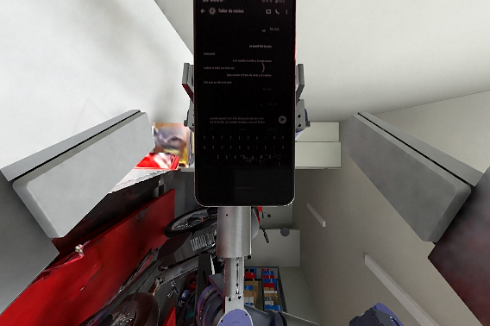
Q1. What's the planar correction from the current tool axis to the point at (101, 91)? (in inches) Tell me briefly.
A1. You'd move 9.0 in left and 1.0 in down.

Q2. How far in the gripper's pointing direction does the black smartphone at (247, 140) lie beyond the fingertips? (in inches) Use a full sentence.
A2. The along-axis distance from the fingertips to the black smartphone at (247, 140) works out to 2.0 in.

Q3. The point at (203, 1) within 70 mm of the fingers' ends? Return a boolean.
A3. False

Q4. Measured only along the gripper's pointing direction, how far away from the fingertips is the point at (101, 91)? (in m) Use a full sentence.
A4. The axial distance from the jaws to the point at (101, 91) is 0.200 m.

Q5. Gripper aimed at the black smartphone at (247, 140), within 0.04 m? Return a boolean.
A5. True

